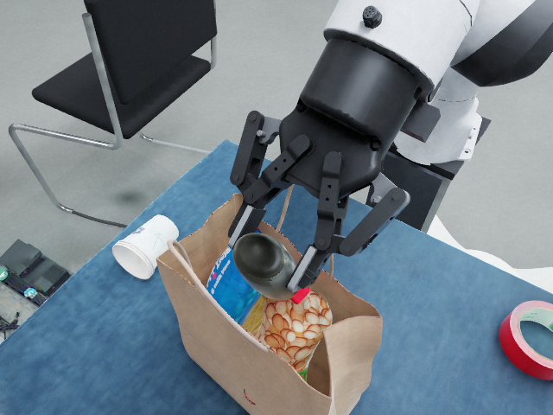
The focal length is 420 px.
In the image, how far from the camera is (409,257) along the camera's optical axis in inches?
28.11

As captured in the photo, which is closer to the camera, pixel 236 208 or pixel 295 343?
pixel 295 343

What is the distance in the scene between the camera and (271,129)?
0.33 m

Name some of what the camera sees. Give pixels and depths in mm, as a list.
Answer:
- paper cup (128, 253): 696 mm
- white cup (155, 231): 675 mm

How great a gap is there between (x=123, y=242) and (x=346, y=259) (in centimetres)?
35.7

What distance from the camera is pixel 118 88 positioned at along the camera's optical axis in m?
1.14

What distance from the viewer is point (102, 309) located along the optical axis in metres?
0.65

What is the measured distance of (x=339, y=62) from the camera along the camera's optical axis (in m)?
0.27

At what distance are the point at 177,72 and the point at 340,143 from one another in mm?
1309

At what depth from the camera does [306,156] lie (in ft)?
1.01

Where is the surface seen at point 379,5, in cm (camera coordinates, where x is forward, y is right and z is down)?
(25.7, 6.3, -12.2)

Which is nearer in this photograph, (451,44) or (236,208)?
(451,44)

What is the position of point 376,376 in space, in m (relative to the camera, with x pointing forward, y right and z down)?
(0.590, 0.139, 0.235)

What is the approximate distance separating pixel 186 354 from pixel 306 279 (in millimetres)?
373

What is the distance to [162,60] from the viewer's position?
1.23m

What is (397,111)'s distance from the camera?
0.914 feet

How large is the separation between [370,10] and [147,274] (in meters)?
0.55

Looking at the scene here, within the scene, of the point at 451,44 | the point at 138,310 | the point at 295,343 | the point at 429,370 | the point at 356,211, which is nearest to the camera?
the point at 451,44
